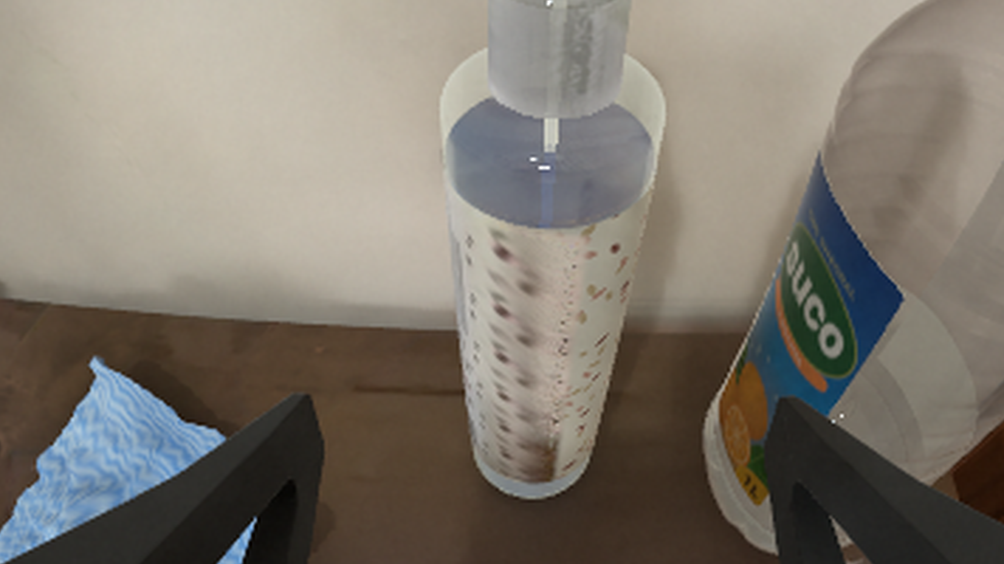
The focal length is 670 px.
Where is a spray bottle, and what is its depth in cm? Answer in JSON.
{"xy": [509, 167], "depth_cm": 11.9}
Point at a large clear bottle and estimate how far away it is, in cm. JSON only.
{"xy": [943, 167], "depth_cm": 10.3}
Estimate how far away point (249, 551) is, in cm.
8.8
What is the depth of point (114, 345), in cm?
27.5
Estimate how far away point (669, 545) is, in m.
0.227
